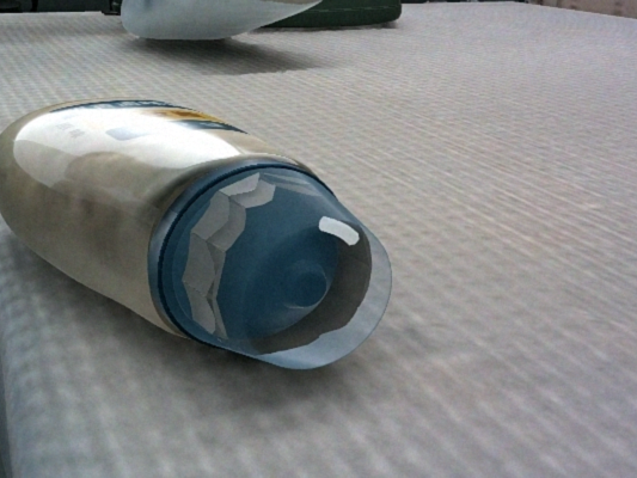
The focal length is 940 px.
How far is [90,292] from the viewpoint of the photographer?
26.3 centimetres

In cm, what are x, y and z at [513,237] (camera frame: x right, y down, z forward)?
(6.5, -0.1, 31.5)

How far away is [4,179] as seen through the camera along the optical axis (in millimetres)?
265

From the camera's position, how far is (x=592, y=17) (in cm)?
103.3

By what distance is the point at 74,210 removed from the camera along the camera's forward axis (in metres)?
0.233

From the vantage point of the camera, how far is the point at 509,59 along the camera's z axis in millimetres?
716

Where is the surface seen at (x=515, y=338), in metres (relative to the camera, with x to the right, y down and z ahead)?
(0.050, 0.025, 0.239)

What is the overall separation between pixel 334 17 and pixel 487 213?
57.1 cm

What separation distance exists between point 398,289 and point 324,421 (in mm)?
78

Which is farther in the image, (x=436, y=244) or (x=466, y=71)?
(x=466, y=71)

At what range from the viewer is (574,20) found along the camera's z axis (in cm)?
99.4

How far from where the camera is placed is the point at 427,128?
0.476m

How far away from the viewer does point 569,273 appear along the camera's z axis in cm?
28.4

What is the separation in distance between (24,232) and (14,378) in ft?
0.164

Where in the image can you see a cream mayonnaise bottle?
(104,183)

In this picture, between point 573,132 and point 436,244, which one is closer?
point 436,244

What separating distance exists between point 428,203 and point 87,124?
139mm

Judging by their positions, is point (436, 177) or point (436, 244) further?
point (436, 177)
